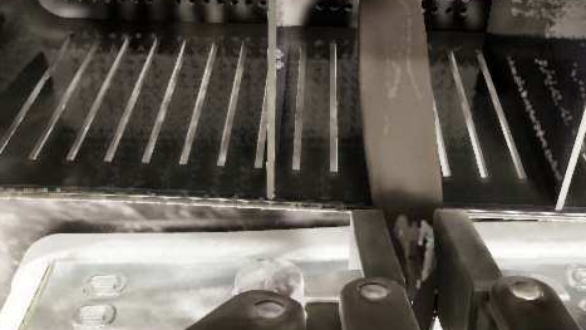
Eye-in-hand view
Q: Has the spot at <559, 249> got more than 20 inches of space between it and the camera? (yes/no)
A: No
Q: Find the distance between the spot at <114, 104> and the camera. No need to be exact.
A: 9 inches
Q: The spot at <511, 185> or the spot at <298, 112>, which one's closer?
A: The spot at <511, 185>
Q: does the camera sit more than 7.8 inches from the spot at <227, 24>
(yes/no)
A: Yes
